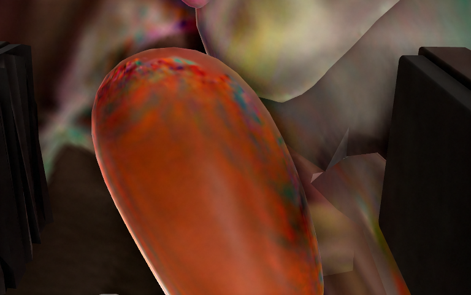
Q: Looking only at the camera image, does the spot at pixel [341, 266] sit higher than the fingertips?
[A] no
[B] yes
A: [A]
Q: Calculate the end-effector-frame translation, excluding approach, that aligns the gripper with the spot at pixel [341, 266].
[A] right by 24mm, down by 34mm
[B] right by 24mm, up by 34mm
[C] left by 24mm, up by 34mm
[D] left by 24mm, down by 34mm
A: [A]
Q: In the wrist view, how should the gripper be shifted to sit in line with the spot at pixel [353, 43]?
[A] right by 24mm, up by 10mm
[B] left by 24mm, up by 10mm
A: [A]
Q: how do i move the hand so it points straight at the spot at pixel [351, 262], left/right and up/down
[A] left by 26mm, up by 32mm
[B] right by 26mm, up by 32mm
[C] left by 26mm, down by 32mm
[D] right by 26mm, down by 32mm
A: [D]
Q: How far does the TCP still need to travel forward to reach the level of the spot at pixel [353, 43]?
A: 22mm
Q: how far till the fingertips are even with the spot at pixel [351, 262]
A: 17mm
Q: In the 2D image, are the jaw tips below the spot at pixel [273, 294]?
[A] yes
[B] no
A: [B]
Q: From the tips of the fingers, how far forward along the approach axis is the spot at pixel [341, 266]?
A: 18mm
